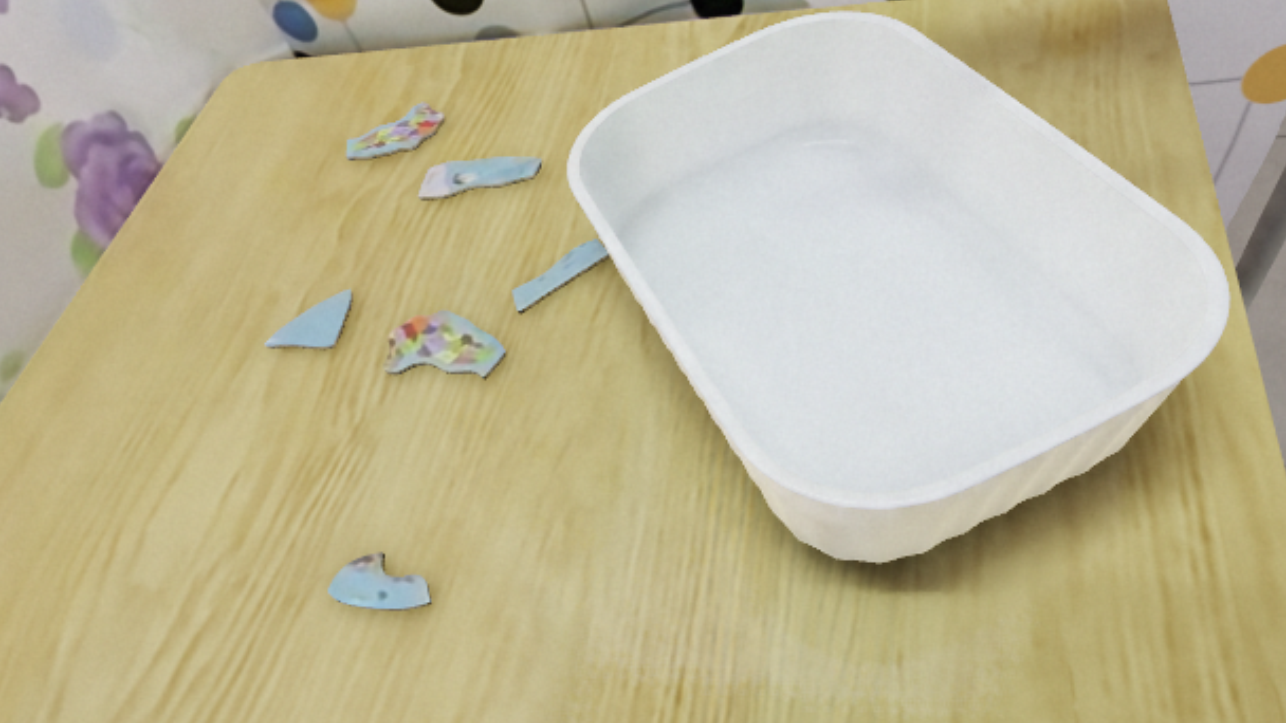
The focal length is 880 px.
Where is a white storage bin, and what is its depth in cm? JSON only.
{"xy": [859, 176], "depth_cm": 43.0}
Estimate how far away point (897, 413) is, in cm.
34.9
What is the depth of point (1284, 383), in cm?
111.2
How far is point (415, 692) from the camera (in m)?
0.336
